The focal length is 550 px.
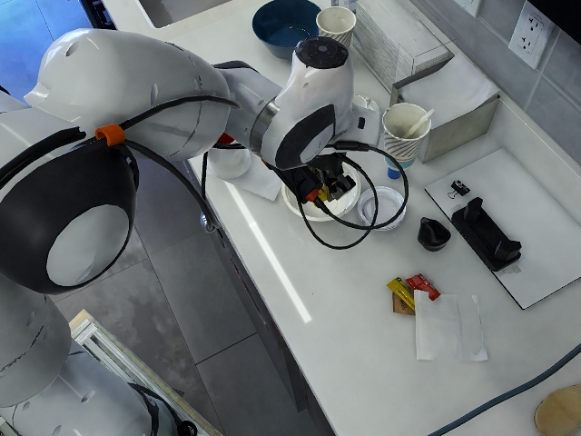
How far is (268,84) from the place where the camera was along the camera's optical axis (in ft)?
2.376

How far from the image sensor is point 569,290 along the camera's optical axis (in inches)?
38.41

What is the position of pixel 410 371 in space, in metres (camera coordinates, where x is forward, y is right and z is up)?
(0.922, 0.203, -0.259)

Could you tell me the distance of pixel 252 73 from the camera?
739 millimetres

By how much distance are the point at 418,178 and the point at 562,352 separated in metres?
0.416

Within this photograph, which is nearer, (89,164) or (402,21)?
(89,164)

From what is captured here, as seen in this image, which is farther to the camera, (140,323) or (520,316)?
(140,323)

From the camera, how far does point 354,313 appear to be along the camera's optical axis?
3.217ft

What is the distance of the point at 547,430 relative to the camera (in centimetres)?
85.5

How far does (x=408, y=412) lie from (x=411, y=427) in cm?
2.3

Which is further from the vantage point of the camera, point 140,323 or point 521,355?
point 140,323

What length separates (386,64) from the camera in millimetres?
1210

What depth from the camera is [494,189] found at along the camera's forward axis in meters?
1.087

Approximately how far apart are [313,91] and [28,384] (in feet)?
1.497

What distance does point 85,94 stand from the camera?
1.332ft

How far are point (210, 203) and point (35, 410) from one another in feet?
2.138

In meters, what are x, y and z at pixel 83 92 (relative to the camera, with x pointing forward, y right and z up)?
(0.406, -0.154, 0.094)
